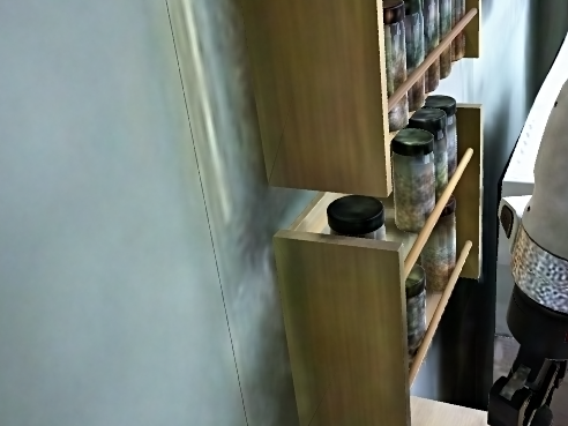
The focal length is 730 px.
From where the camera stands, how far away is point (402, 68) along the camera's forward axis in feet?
1.947

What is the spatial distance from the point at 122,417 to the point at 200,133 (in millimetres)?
191

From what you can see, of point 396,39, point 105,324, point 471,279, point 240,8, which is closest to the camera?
point 105,324

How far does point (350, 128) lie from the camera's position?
54.6 cm

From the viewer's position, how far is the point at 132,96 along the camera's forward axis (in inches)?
16.89

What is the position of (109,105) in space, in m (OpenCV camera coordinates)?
(-0.098, -0.060, 0.411)

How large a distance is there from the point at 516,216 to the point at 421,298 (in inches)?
7.51

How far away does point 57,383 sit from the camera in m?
0.393

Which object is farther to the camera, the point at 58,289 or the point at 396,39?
the point at 396,39

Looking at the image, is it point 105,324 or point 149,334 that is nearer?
point 105,324

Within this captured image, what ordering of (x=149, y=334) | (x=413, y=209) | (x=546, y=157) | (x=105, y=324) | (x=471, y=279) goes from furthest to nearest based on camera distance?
(x=471, y=279)
(x=413, y=209)
(x=546, y=157)
(x=149, y=334)
(x=105, y=324)

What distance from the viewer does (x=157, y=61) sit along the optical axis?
1.471 ft

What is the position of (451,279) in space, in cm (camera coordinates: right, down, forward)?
(19.1, 7.6, 83.0)

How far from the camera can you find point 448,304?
4.381 feet

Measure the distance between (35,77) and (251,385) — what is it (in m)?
0.341

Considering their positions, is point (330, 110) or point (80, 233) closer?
point (80, 233)

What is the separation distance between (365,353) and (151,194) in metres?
0.274

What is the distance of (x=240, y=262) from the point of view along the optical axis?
57.3 centimetres

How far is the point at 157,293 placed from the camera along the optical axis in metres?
0.472

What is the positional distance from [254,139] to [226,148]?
0.044 metres

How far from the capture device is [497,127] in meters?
1.658

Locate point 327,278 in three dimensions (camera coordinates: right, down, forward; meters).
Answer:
(0.036, 0.055, 0.616)

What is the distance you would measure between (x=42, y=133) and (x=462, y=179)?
59.7 centimetres
